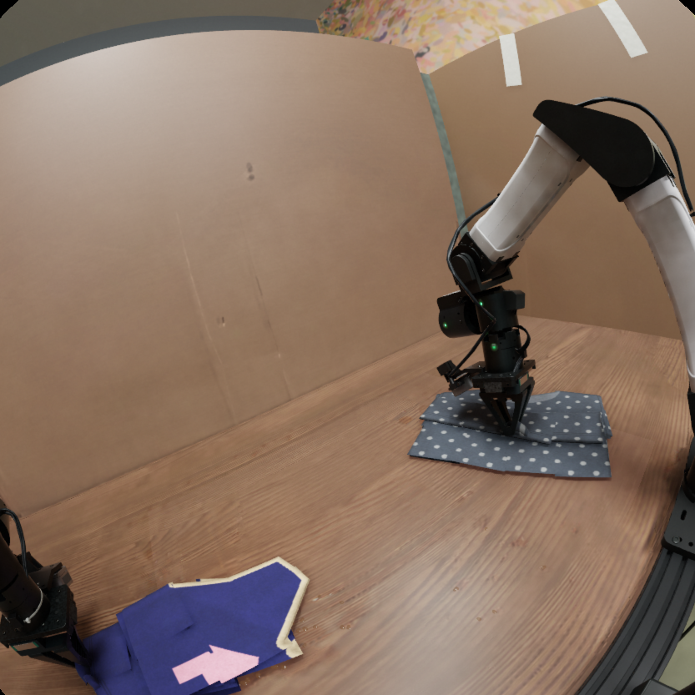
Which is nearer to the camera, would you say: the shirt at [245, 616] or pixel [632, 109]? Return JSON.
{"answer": "shirt at [245, 616]"}
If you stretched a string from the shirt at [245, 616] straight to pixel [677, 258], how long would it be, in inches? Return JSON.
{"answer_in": 21.1}
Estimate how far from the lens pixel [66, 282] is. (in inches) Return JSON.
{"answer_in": 18.6}
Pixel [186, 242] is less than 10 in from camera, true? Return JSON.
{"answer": false}
